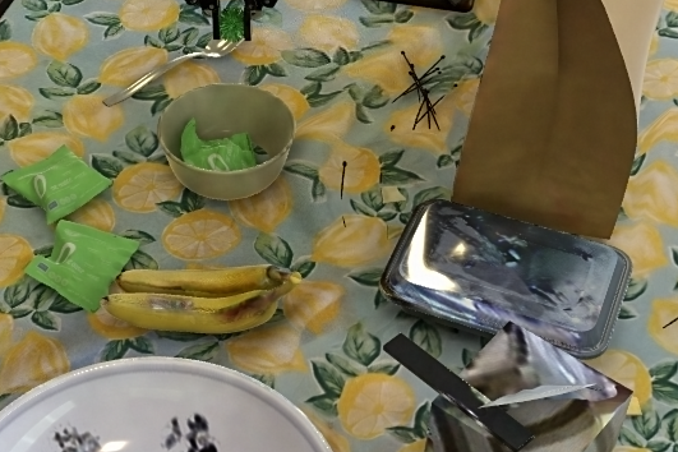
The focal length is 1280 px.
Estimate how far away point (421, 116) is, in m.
1.45
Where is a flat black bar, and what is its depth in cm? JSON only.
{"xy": [424, 361], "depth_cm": 104.9}
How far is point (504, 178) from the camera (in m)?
1.31
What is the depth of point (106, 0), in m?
1.61
